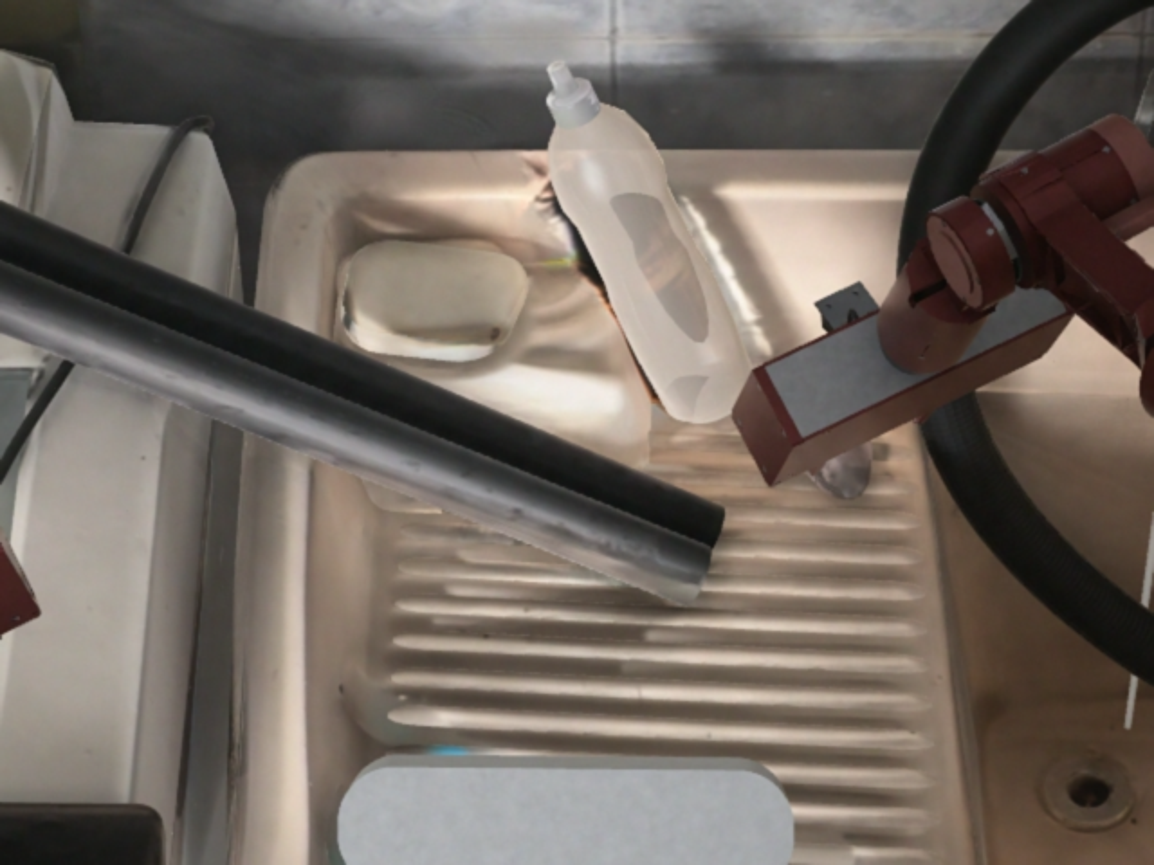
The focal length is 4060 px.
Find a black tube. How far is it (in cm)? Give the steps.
Location: (107, 354)
Endpoints: (334, 466), (358, 405)
Size in the image = √((358 - 334)² + (466 - 405)²) = 66 px
True size ≈ 3.4 cm
Distance from the camera = focal length · true size / size in the image = 4060 · 3.4 / 66 = 209.2 cm
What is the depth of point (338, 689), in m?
2.054
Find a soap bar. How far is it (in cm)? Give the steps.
Location: (457, 305)
Endpoints: (344, 291), (519, 312)
Size in the image = √((519 - 344)² + (312 - 291)²) = 176 px
True size ≈ 9.4 cm
Distance from the camera = focal length · true size / size in the image = 4060 · 9.4 / 176 = 216.8 cm
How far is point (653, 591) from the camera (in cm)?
211.1
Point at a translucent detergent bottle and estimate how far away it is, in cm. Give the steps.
Location: (704, 364)
Endpoints: (606, 285), (695, 245)
Size in the image = √((695 - 606)² + (285 - 245)²) = 98 px
True size ≈ 5.3 cm
Distance from the camera = focal length · true size / size in the image = 4060 · 5.3 / 98 = 219.6 cm
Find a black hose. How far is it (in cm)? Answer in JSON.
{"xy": [970, 440], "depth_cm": 221.1}
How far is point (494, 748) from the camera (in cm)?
204.6
